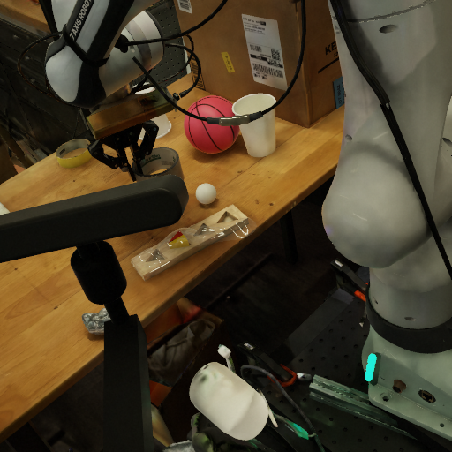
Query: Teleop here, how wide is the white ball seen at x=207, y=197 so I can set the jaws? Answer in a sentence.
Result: The white ball seen at x=207, y=197 is approximately 3.8 cm in width.
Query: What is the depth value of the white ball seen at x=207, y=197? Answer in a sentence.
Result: Seen from the camera, the white ball seen at x=207, y=197 lies at a depth of 109.3 cm.
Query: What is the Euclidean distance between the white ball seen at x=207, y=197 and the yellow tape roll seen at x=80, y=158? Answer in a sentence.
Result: Measured point to point, the white ball seen at x=207, y=197 and the yellow tape roll seen at x=80, y=158 are 37.1 cm apart.
